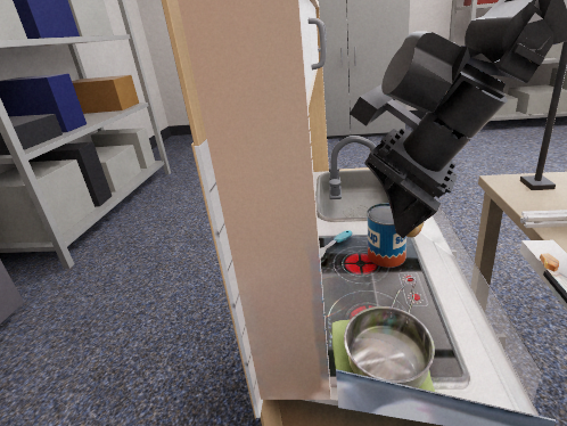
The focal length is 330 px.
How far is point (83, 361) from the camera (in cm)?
102.0
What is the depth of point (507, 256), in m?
1.30
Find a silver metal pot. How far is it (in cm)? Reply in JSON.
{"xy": [389, 341], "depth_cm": 40.3}
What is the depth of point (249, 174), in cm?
25.4
